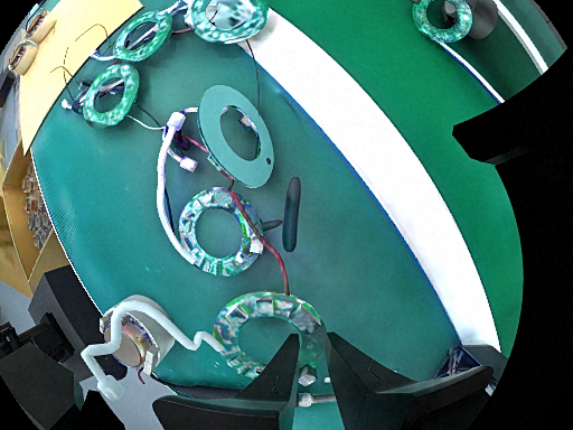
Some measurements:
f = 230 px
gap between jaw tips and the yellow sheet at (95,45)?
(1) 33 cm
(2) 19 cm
(1)

